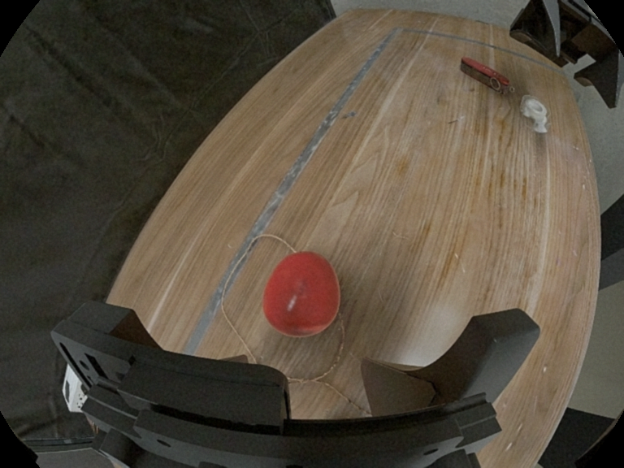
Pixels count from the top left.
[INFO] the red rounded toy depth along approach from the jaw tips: 6.3 centimetres
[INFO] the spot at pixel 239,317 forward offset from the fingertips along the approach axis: 12.7 centimetres
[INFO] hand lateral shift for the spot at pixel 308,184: Right 0.1 centimetres
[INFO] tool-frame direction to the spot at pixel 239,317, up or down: Down
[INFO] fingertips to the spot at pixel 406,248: Right 11.2 centimetres, then up 2.2 centimetres, then forward 13.4 centimetres
